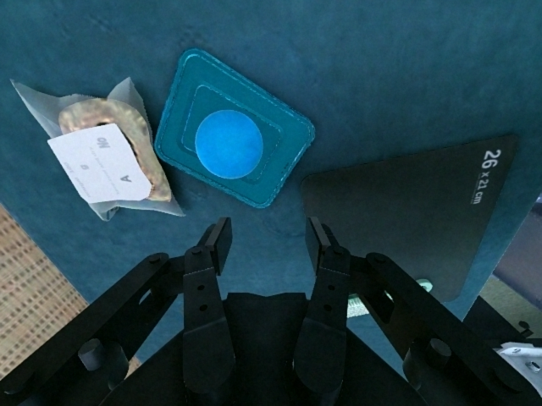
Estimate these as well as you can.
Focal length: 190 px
Tell me the distance between the blue ball near (x=241, y=143) and pixel (x=48, y=62). [mm] Format: JSON
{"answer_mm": 204}
Tell me the distance between pixel (x=341, y=292) and pixel (x=439, y=88). [mm] Format: JSON
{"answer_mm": 242}
Tell me the distance between pixel (x=306, y=356) and pixel (x=31, y=296). [mm] Format: JSON
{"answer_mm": 702}
Tell me the distance between pixel (x=186, y=180) and pixel (x=112, y=263). [mm] Format: JSON
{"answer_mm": 200}
